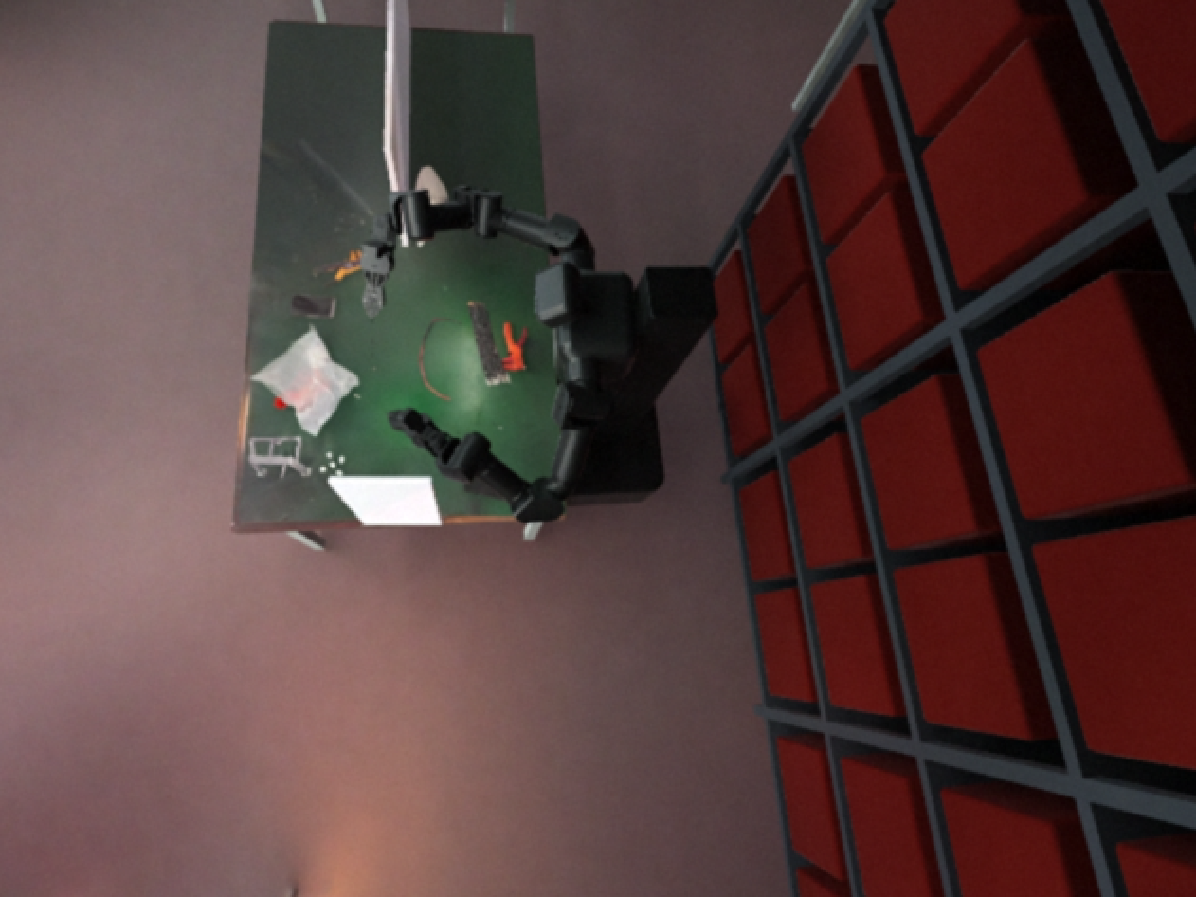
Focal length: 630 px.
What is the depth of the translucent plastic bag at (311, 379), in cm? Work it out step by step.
Physical size ≈ 21.1 cm
Edges: (281, 407), (332, 362)
Size in pixels = sqrt((332 - 281)^2 + (407 - 362)^2) = 68 px
Depth = focal length * physical size / size in pixels = 630 * 21.1 / 68 = 195.5 cm
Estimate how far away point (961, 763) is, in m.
1.49
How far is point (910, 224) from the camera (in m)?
1.70
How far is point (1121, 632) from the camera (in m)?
1.13
